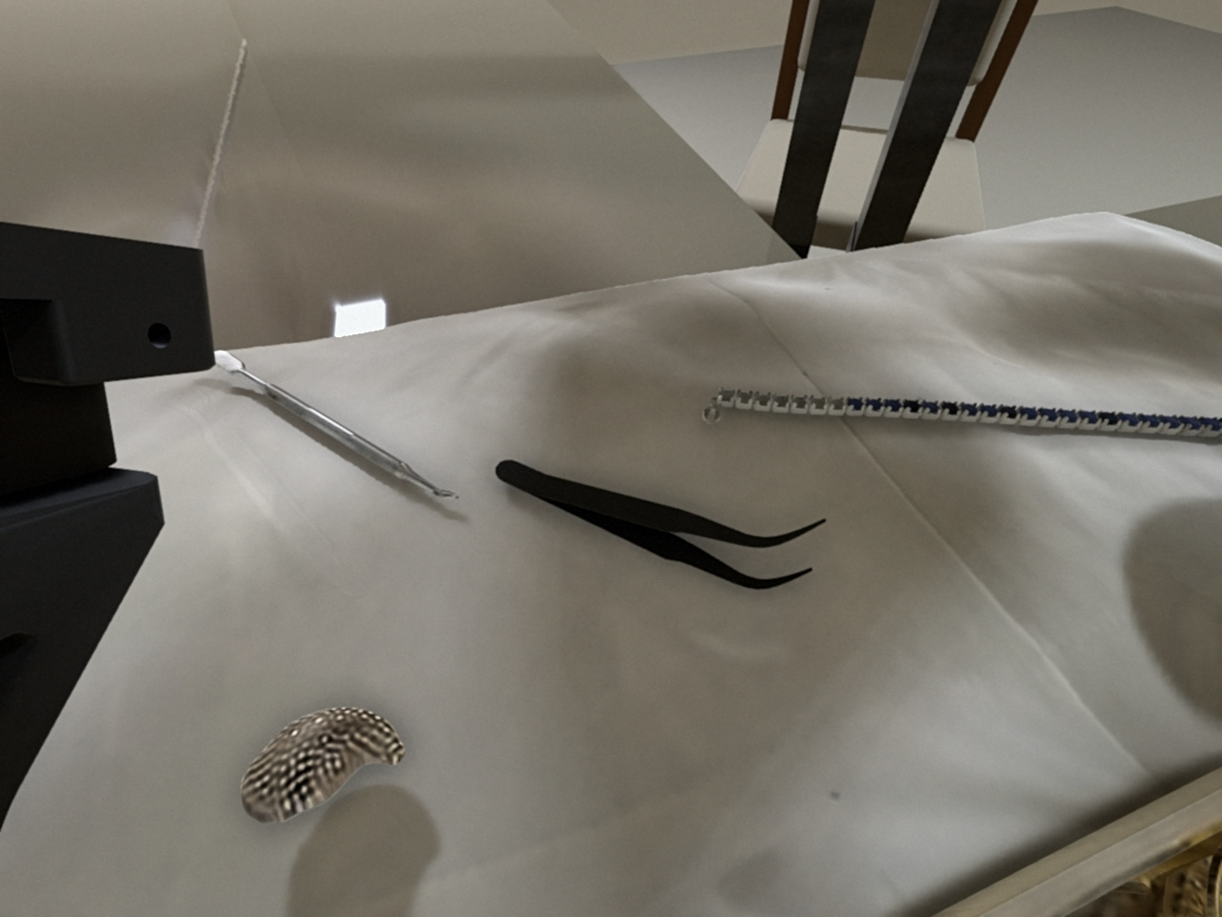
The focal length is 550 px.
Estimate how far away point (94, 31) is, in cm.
67.0
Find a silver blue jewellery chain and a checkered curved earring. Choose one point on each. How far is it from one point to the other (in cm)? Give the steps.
Silver blue jewellery chain: pixel (1169, 428), depth ≈ 18.0 cm
Checkered curved earring: pixel (326, 764), depth ≈ 10.9 cm
Gap in the image plane ≈ 25.0 cm
Depth gap = 18.0 − 10.9 = 7.1 cm
Distance = √(gap in the image plane² + depth gap²) = √(25.0² + 7.1²) = 26.0 cm
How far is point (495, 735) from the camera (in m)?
0.129
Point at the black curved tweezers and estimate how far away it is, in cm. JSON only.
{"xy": [642, 519], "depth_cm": 15.3}
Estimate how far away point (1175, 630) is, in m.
0.144
